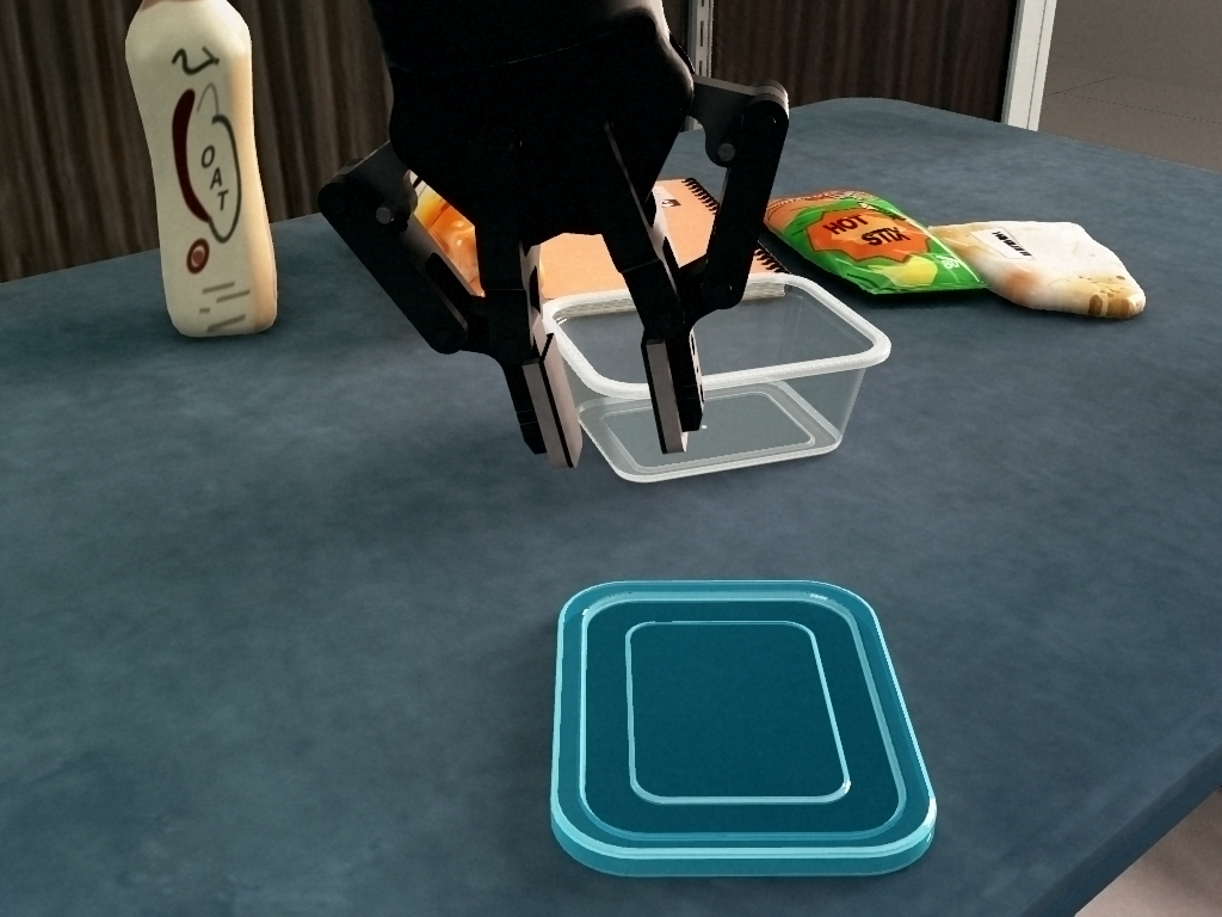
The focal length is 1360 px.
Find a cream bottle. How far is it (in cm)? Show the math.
Pixel: (197, 195)
Endpoints: (152, 171), (257, 160)
Apparent size = √((257 − 152)² + (171 − 160)²) = 106 px
Actual size ≈ 5.5 cm
Depth = focal length × actual size / apparent size = 1360 × 5.5 / 106 = 70.6 cm
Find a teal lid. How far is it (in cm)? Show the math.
Pixel: (782, 670)
Endpoints: (553, 728), (912, 728)
Apparent size = 912 − 553 = 359 px
Actual size ≈ 11.7 cm
Depth = focal length × actual size / apparent size = 1360 × 11.7 / 359 = 44.3 cm
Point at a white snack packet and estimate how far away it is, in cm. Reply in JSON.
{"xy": [1024, 259], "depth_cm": 82.2}
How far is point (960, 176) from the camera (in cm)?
105.0
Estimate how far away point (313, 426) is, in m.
0.662
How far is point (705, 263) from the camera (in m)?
0.387
